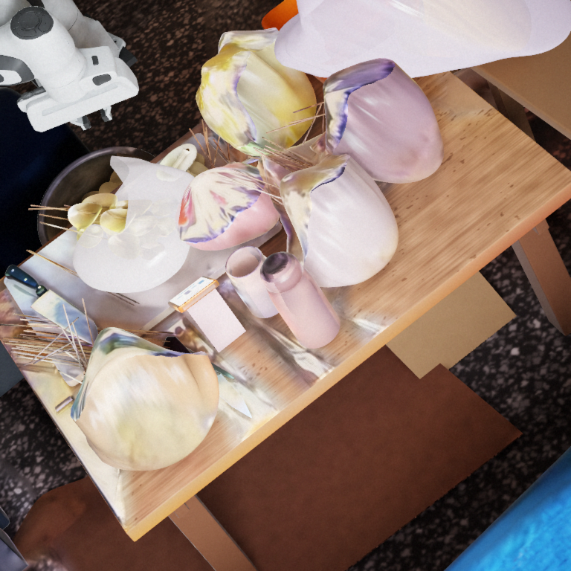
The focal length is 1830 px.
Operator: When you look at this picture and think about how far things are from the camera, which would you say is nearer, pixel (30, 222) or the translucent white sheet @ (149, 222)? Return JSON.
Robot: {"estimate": "translucent white sheet @ (149, 222)"}
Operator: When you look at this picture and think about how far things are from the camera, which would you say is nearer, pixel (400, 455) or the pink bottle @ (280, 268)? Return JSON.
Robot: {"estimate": "pink bottle @ (280, 268)"}
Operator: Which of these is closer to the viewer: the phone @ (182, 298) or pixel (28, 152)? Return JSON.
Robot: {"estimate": "phone @ (182, 298)"}
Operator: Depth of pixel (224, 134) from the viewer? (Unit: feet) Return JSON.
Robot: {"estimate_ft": 10.2}
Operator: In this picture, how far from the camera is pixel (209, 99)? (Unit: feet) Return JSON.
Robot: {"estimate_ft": 10.2}
